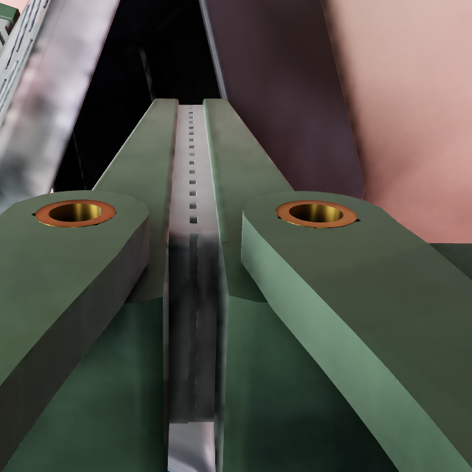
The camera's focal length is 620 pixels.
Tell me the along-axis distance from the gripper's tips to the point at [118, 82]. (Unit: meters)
Looks like 0.106 meters.
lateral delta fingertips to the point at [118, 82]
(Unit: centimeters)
2.5 centimeters to the left, approximately.
